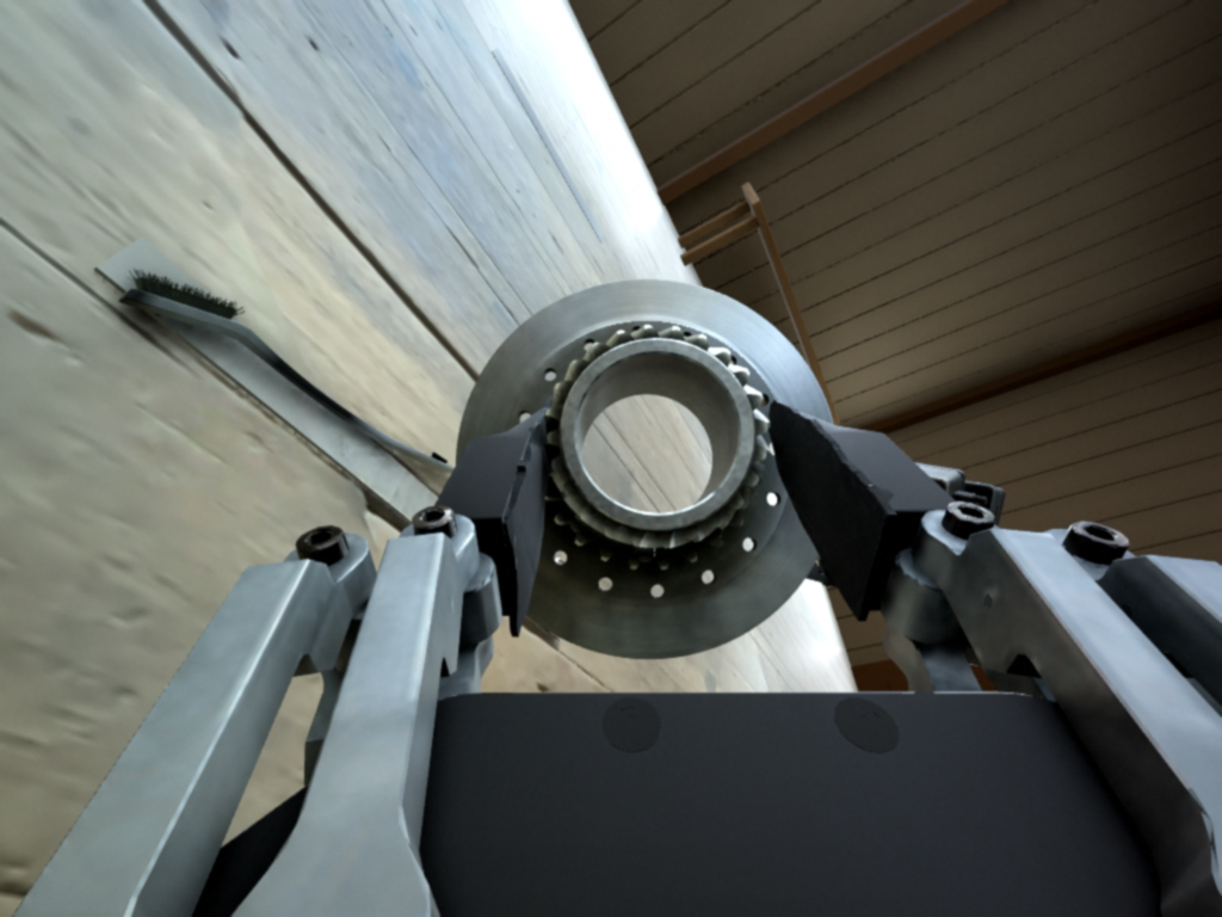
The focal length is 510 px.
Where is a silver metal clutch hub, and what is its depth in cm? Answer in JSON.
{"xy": [585, 393], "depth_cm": 10.5}
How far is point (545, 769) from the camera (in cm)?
3.9
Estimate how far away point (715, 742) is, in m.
0.04
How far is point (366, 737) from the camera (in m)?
0.04
